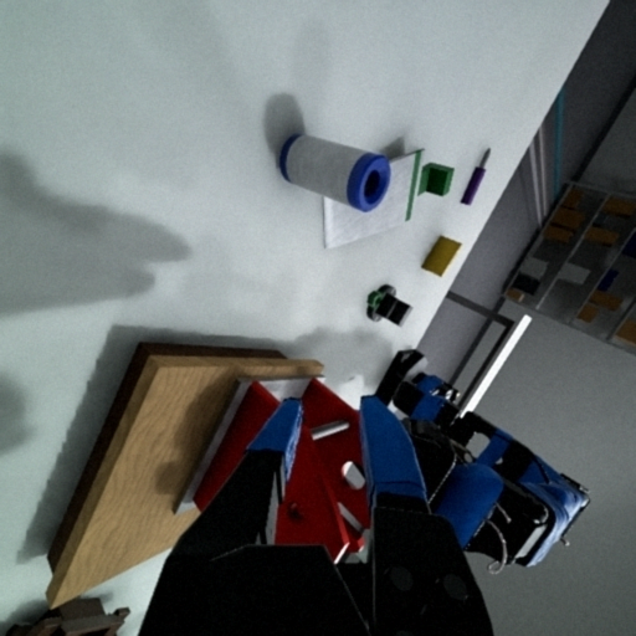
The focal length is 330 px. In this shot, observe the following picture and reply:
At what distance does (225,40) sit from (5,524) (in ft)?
0.81

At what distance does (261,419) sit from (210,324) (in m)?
0.06

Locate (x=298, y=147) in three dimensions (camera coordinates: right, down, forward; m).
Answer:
(-0.010, -0.086, 0.167)

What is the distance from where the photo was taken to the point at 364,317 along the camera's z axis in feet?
1.15

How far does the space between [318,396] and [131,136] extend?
0.19 metres

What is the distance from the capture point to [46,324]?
0.13m

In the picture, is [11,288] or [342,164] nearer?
[11,288]

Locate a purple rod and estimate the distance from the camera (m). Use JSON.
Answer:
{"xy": [475, 178], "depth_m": 0.369}

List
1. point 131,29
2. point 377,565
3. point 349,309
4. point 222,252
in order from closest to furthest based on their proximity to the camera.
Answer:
point 377,565, point 131,29, point 222,252, point 349,309

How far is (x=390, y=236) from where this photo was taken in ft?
1.00

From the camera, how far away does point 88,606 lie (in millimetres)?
234

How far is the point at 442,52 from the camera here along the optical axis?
0.761 feet

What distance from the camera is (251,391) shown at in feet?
0.63

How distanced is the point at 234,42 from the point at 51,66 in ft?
0.22

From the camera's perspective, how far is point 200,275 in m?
0.18

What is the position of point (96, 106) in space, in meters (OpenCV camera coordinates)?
(-0.076, -0.072, 0.113)

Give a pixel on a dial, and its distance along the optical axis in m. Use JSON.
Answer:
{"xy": [388, 308], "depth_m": 0.336}

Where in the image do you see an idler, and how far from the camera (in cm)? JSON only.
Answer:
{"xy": [340, 175], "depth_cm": 15.2}

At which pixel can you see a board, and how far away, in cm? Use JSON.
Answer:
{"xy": [172, 395], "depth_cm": 16.1}

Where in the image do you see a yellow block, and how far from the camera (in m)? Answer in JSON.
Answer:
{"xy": [445, 246], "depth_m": 0.383}

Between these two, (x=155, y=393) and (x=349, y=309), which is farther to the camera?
(x=349, y=309)

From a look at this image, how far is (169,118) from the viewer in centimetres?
13.0
